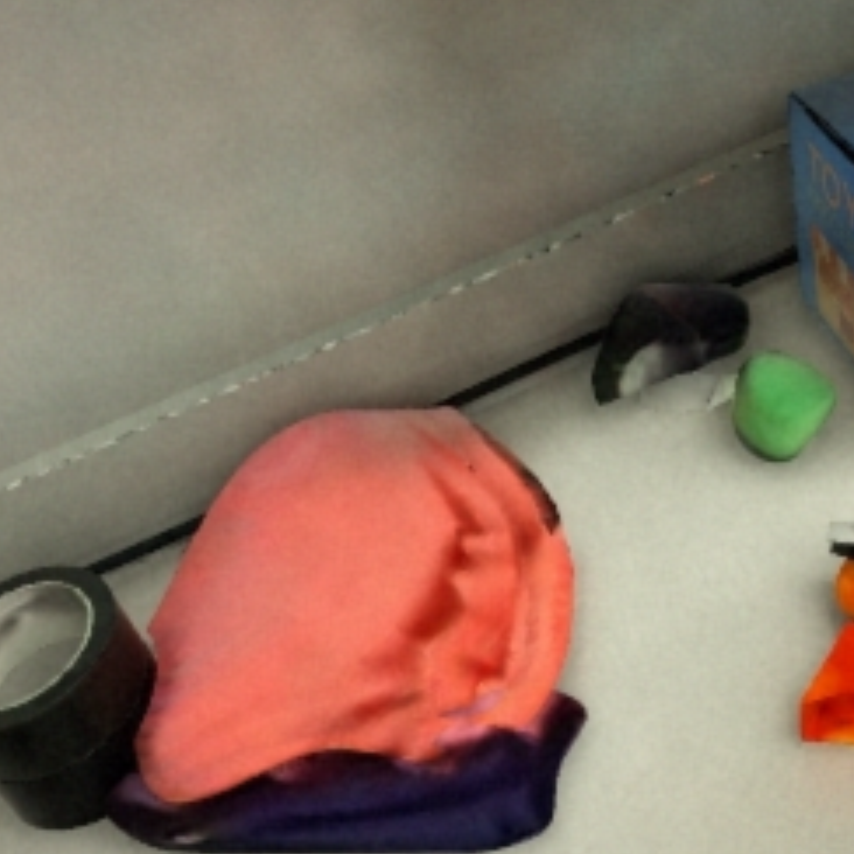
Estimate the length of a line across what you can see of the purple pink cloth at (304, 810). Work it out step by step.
Physical size ≈ 23.5 cm
Opposite edges: (140, 841), (559, 764)
Size in pixels = √((559 − 140)² + (841 − 764)²) = 426 px
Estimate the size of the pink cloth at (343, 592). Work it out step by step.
Physical size ≈ 26.2 cm
Opposite edges: (147, 627), (570, 552)
Size in pixels = √((570 − 147)² + (627 − 552)²) = 430 px
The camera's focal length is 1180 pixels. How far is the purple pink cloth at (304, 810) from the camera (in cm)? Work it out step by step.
Distance from the camera = focal length × physical size / size in pixels = 1180 × 23.5 / 426 = 65.1 cm
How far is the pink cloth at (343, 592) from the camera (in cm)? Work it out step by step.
Distance from the camera = focal length × physical size / size in pixels = 1180 × 26.2 / 430 = 71.9 cm
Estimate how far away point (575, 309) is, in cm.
84.9
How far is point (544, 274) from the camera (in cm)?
81.8
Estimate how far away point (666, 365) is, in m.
0.83
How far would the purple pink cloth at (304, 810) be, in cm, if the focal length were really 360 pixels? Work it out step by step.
Distance from the camera = focal length × physical size / size in pixels = 360 × 23.5 / 426 = 19.9 cm
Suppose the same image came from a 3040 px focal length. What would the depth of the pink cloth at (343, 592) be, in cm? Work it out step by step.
Distance from the camera = focal length × physical size / size in pixels = 3040 × 26.2 / 430 = 185.2 cm
